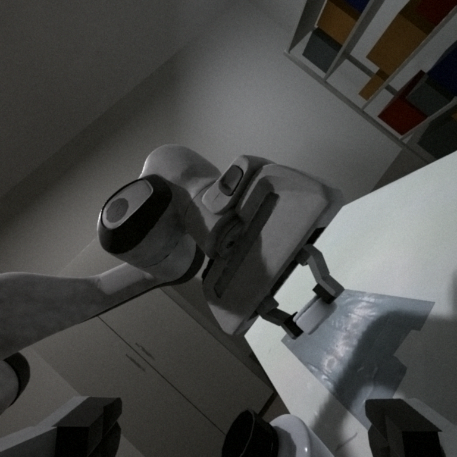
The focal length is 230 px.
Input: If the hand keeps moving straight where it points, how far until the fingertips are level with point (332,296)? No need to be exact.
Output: 0.12 meters
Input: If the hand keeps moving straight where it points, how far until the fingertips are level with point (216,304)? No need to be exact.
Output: 0.20 meters
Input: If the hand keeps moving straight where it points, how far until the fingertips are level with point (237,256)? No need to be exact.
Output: 0.17 meters
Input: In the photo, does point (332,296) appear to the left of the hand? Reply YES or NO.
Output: NO
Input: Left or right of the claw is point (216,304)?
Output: Left
